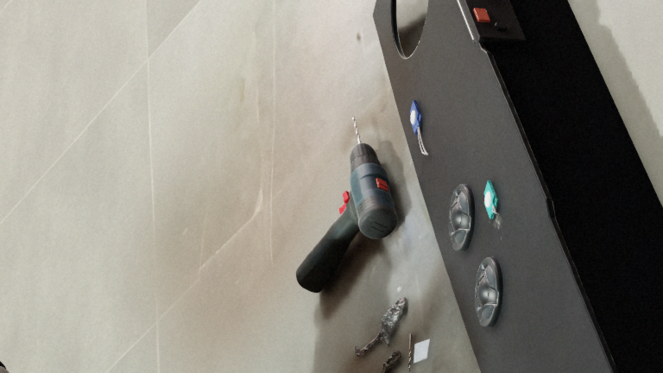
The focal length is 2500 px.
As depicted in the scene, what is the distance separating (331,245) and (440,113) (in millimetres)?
279

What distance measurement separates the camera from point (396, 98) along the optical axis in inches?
136.68

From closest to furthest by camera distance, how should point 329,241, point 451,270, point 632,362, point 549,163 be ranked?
point 632,362
point 549,163
point 451,270
point 329,241

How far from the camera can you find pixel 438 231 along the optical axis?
10.671 ft

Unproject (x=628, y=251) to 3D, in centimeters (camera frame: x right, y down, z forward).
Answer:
(33.4, 7.3, 281.6)

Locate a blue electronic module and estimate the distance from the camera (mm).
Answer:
(414, 110), 3364 mm

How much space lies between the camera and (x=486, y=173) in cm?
307.1

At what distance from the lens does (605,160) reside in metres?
2.960

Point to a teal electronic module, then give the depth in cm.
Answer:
[489,189], 303.7 cm

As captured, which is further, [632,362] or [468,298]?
[468,298]

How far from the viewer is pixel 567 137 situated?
9.799ft

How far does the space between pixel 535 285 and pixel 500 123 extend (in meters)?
0.247

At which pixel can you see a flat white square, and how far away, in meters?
(422, 347), 3.198 meters

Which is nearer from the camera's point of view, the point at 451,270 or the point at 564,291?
the point at 564,291

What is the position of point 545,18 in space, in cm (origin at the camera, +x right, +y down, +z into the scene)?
(27.4, -21.5, 320.5)

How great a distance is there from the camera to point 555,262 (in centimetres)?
281.6

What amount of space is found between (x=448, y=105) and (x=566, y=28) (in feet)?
0.602

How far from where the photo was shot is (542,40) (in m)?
3.160

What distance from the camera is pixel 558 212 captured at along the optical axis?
9.371 feet

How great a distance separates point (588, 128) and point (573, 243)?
24.2cm
